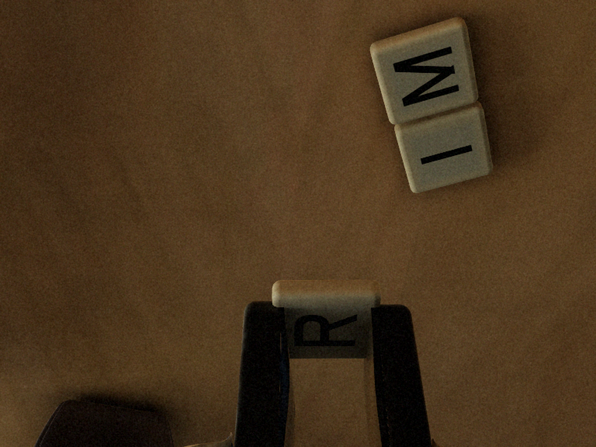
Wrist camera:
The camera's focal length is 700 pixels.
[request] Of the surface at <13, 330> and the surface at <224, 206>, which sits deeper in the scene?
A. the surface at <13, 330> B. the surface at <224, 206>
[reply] A
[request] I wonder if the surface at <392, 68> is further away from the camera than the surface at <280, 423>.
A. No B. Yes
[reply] B
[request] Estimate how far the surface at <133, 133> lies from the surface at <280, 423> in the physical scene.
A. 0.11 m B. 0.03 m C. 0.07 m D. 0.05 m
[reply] C
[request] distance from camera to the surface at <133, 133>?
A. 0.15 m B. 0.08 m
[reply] A
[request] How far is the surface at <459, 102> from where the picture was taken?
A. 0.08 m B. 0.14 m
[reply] B
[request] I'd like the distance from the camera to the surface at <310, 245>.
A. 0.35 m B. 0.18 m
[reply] B
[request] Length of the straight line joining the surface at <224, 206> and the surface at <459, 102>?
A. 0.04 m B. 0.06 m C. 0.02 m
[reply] B
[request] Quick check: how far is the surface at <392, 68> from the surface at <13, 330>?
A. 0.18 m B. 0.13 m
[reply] B
